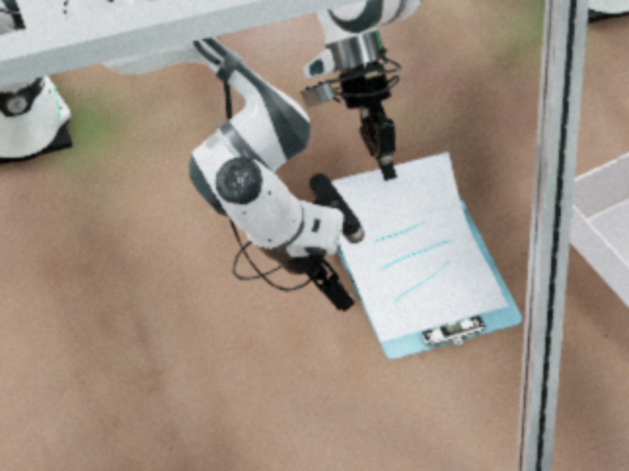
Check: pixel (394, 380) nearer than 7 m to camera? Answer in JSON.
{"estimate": true}

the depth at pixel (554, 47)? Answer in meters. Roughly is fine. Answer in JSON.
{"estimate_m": 3.4}

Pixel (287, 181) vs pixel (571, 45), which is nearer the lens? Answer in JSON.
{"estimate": "pixel (571, 45)"}

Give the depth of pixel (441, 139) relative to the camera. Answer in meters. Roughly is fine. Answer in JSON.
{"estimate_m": 4.6}

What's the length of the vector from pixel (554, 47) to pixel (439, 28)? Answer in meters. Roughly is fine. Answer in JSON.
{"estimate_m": 1.4}

